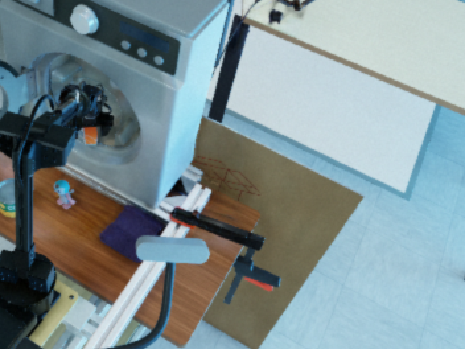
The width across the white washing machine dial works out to 50 millimetres.
